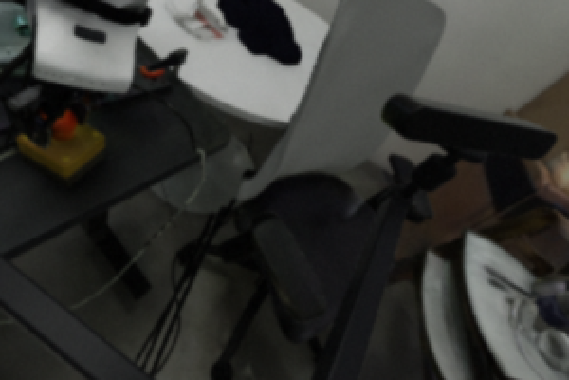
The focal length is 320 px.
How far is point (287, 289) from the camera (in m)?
0.634
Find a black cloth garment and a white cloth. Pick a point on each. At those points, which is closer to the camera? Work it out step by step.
Black cloth garment: pixel (256, 12), depth ≈ 103.6 cm
White cloth: pixel (198, 19), depth ≈ 93.3 cm
Depths: 93.3 < 103.6
Answer: white cloth
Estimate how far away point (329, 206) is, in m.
1.053
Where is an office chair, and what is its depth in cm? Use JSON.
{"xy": [319, 255], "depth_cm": 91.1}
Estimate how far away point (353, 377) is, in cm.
20.2
